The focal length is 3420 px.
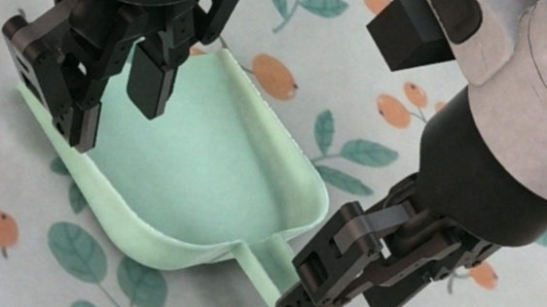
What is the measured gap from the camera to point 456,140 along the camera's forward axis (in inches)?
60.45

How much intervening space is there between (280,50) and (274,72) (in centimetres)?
1.8

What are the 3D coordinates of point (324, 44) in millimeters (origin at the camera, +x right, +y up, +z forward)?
(28, 59, 1843)

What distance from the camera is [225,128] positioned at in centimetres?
175.6

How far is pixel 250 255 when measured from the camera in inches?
65.72

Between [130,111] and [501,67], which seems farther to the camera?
[130,111]

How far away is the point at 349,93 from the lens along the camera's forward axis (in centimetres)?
183.3

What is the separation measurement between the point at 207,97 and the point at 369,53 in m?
0.14

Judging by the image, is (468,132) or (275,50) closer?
(468,132)

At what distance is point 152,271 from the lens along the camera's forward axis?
1.67m

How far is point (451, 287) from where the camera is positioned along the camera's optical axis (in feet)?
5.89

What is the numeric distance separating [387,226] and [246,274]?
0.569 ft

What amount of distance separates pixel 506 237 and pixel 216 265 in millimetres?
203

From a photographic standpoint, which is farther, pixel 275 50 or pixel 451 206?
pixel 275 50

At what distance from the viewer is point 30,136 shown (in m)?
1.68

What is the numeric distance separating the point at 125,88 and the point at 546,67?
312 mm

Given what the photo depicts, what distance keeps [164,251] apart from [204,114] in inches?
4.72

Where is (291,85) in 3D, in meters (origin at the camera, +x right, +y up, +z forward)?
(0.010, 0.036, 1.809)

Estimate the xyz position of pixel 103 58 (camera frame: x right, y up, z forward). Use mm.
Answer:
(-78, 44, 1571)

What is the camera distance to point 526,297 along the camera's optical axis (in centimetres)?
182.6

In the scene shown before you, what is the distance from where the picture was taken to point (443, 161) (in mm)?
1542
